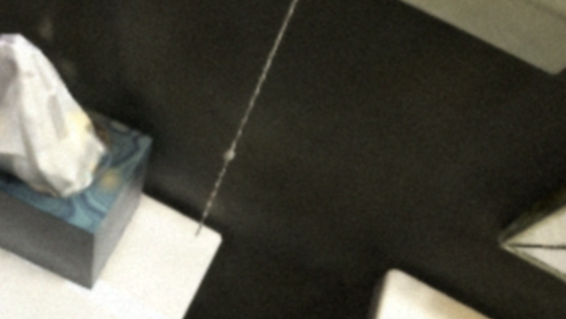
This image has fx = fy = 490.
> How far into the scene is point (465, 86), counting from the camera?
34.7 cm
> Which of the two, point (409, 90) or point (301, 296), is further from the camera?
Point (301, 296)
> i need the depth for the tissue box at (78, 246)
40.2 cm
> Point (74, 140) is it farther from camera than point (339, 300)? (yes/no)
No
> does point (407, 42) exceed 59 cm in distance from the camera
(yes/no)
No
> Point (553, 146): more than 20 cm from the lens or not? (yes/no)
Yes
